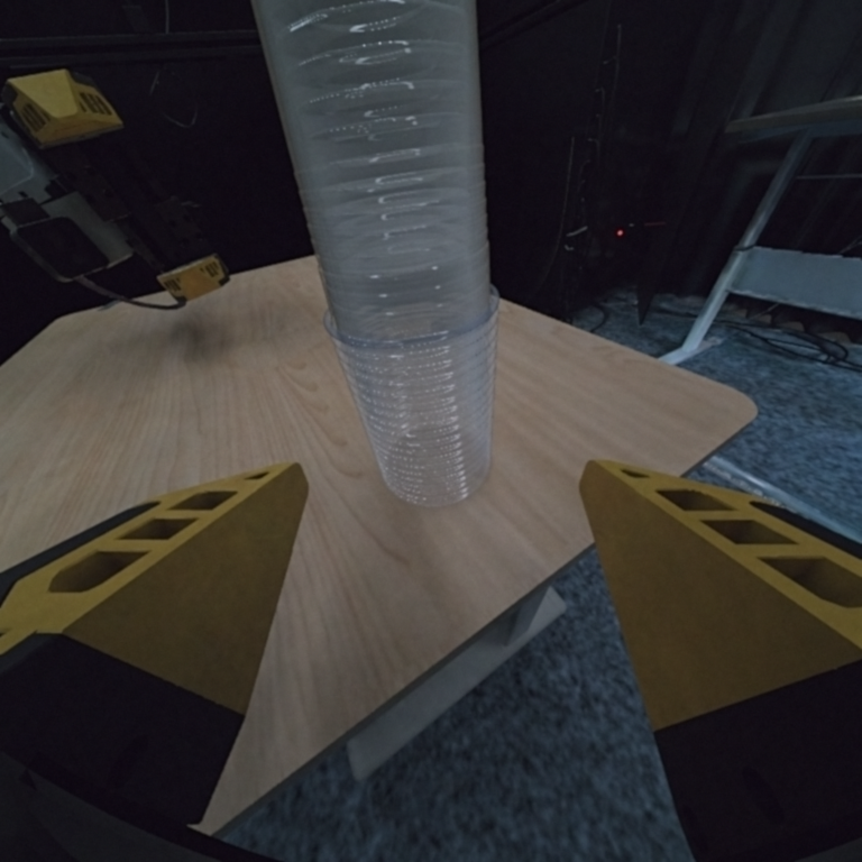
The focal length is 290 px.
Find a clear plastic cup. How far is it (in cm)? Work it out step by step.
Pixel: (364, 190)
Edge pixels: (295, 176), (483, 161)
Size in the image = √((483 − 295)² + (176 − 161)²) = 189 px
True size ≈ 5.0 cm
Depth = focal length × true size / size in the image = 290 × 5.0 / 189 = 7.7 cm
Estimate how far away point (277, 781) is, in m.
0.093
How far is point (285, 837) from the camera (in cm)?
45.2
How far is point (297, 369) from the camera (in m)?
0.289
